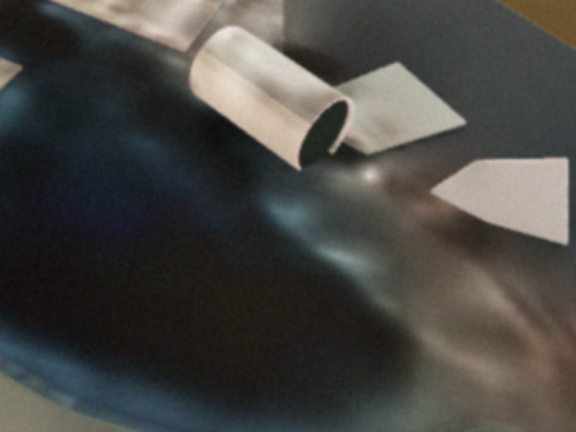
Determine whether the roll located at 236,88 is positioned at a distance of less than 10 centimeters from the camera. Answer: no
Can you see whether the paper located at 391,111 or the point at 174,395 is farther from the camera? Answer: the paper located at 391,111
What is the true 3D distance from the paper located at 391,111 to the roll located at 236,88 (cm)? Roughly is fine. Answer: ~6 centimeters
